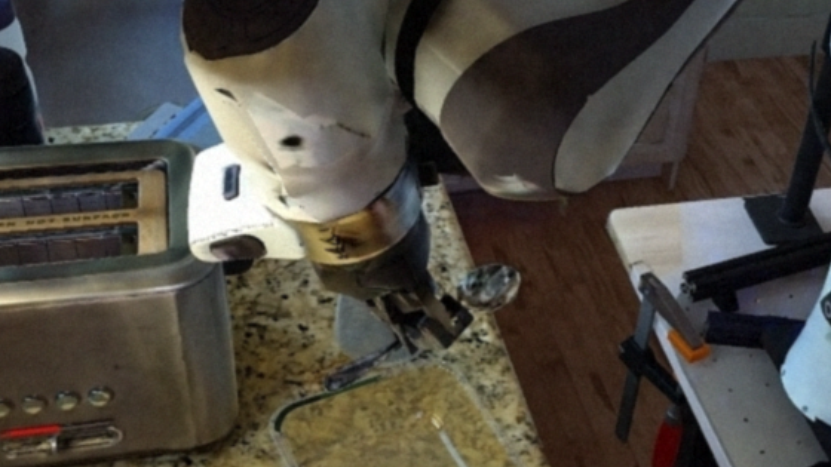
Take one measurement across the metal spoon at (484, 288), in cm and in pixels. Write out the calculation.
Physical span: about 4.9 cm
Endpoints: (455, 288), (519, 288)
Apparent span = 519 - 455 = 64 px
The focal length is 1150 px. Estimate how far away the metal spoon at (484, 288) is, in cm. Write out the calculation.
Depth = focal length * physical span / apparent span = 1150 * 4.9 / 64 = 88.0 cm
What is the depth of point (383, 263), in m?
0.651
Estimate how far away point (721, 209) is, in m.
1.384
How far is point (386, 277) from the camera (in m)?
0.660
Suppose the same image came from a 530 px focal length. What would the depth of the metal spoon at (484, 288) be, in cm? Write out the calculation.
Depth = focal length * physical span / apparent span = 530 * 4.9 / 64 = 40.6 cm
